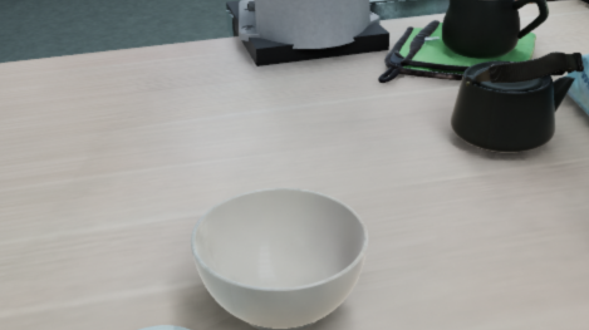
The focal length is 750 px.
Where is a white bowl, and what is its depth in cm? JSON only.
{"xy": [303, 234], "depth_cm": 55.2}
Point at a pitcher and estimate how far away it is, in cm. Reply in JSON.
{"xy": [472, 33], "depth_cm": 86.4}
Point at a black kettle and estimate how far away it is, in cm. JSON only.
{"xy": [485, 119], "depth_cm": 68.4}
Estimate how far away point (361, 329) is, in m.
0.500
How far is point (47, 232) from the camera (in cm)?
62.3
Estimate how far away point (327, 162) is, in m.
0.704
